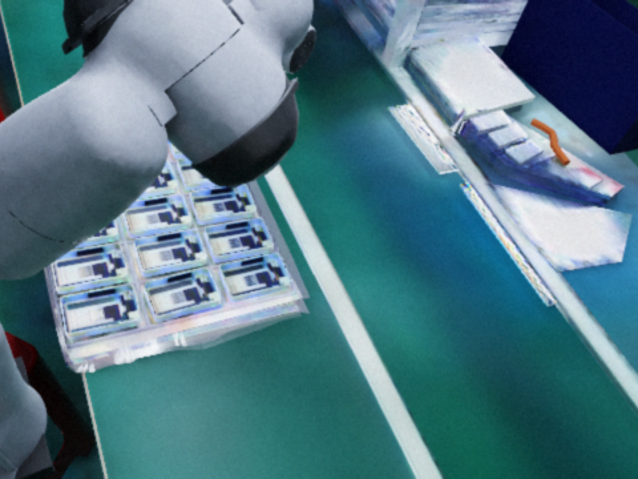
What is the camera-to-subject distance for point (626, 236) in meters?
1.35

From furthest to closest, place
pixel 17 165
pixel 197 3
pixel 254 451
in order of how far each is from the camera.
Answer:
pixel 254 451, pixel 197 3, pixel 17 165

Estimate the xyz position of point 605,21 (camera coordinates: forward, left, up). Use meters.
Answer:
(1.431, -0.646, 0.490)

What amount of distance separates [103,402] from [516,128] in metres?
1.05

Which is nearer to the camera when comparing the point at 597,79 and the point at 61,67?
the point at 61,67

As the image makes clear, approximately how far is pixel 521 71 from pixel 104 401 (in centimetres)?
130.9

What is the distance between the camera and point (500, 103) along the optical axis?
4.890ft

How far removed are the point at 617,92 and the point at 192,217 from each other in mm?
1018

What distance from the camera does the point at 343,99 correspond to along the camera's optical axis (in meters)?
1.49

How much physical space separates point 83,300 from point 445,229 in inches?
27.51

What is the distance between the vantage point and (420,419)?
3.301ft

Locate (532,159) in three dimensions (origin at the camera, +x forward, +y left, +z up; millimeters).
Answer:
(1407, -473, 178)

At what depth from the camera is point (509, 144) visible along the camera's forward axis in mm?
1420

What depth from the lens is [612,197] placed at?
4.581 feet

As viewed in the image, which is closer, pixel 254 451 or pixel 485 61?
pixel 254 451

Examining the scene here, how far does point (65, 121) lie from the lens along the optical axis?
440mm

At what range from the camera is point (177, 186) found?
3.753ft
